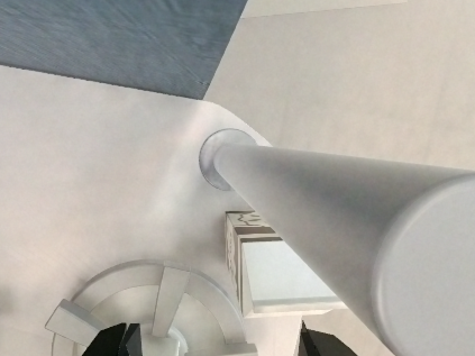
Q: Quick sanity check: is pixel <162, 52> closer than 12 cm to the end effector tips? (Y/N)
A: Y
